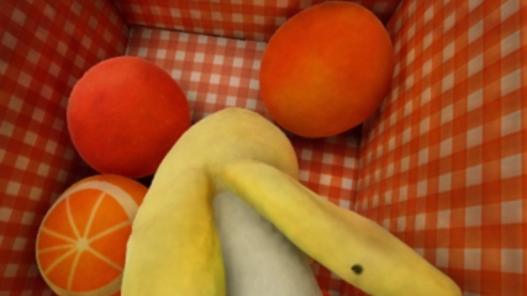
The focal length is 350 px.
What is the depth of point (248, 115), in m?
0.138
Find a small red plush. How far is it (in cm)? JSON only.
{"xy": [126, 128], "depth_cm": 13.5}
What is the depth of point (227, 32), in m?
0.180
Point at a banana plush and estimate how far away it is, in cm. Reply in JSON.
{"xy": [194, 230], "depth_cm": 8.2}
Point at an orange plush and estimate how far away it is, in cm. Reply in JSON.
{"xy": [343, 42], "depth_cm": 13.0}
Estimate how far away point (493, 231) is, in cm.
8.2
